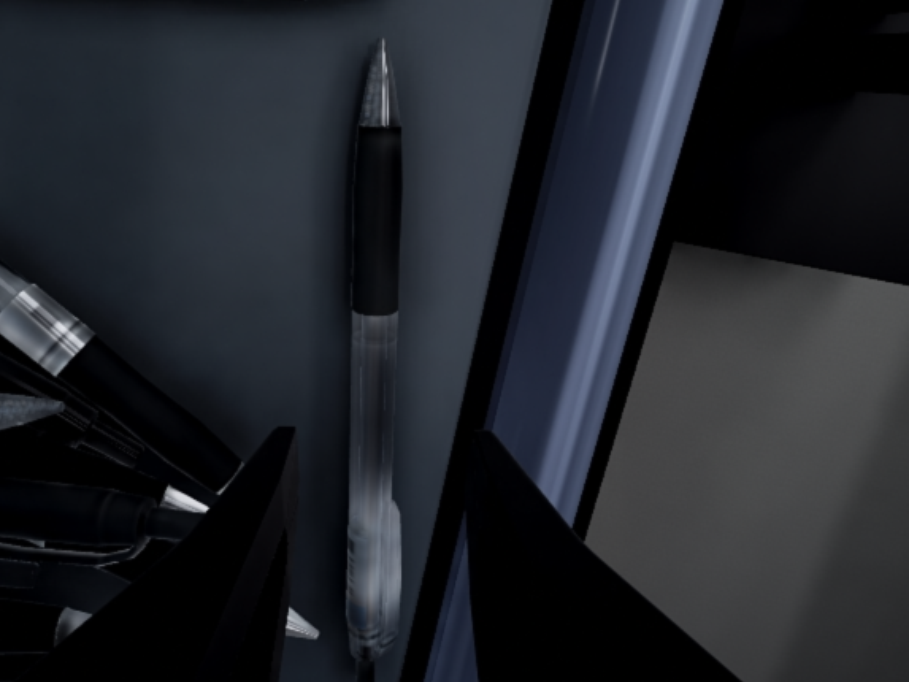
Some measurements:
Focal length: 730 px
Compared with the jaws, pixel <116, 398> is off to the left.
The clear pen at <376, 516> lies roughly 4.2 centimetres from the fingertips.
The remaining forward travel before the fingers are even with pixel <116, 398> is 2.6 centimetres.
